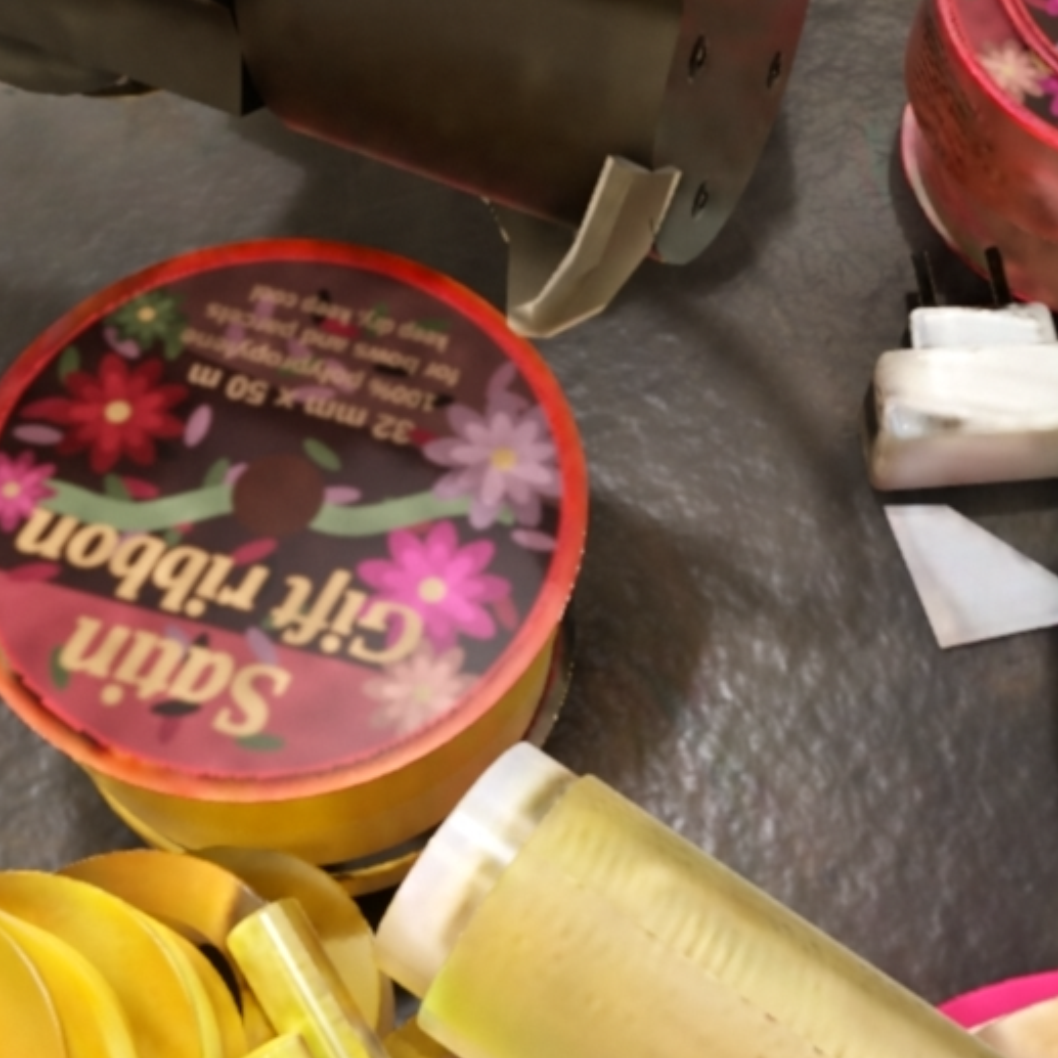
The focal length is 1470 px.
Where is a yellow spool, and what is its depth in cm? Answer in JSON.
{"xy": [242, 543], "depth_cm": 23.0}
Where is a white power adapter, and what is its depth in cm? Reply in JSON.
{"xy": [942, 383], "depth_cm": 31.7}
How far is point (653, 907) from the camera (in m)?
0.185
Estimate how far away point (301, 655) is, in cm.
22.4
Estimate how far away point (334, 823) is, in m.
0.242
